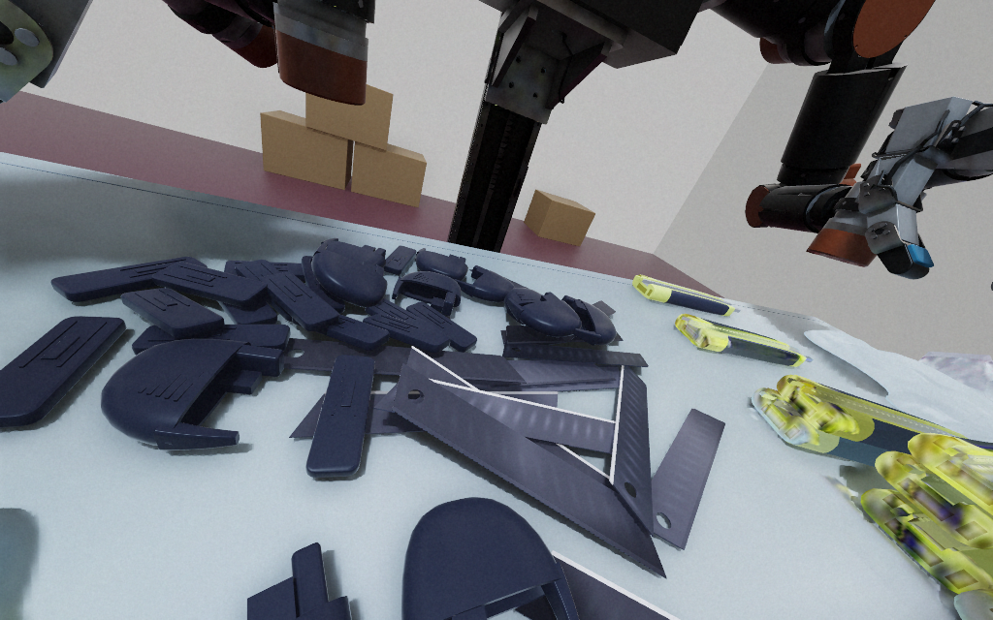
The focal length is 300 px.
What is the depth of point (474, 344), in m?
0.16
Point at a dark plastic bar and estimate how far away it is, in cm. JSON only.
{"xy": [119, 278], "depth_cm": 11.8}
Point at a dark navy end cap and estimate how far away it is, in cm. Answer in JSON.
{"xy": [171, 397], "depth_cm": 8.1}
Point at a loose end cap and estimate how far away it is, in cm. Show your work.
Position in the image: (462, 555)
Opposite edges: (404, 558), (554, 558)
Size in the image = 554 - 404 = 150 px
Physical size: about 3.7 cm
Distance from the camera = focal length * physical size / size in the image = 300 * 3.7 / 150 = 7.4 cm
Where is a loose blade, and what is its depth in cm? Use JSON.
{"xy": [624, 448], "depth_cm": 12.2}
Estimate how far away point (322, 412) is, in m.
0.09
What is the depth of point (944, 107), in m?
0.26
